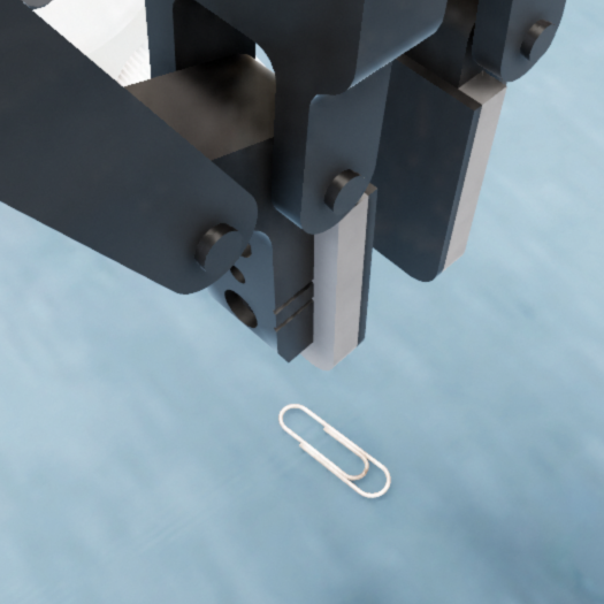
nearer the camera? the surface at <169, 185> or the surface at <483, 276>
surface at <169, 185>
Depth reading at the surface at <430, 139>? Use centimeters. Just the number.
13.9
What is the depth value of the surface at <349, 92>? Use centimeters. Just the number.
10.2
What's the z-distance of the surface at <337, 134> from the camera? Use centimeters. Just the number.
10.5
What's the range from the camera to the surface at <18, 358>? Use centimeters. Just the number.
22.1
